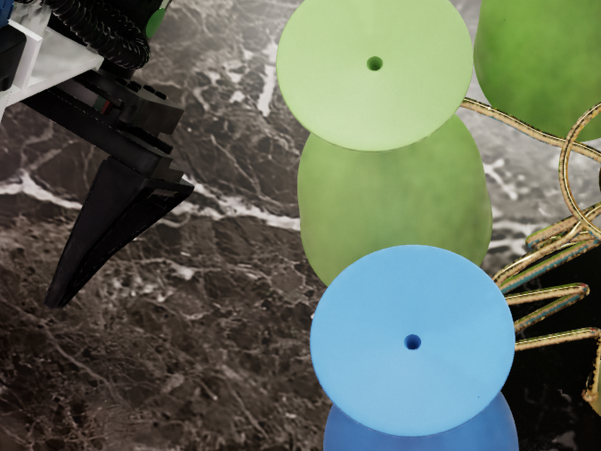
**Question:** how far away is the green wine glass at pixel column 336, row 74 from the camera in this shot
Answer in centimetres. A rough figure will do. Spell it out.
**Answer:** One hundred nineteen centimetres

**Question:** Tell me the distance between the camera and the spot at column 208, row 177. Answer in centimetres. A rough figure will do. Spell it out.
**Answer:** One hundred fifty centimetres

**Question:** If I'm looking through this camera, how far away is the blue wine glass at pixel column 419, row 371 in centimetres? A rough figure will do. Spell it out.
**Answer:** One hundred fourteen centimetres

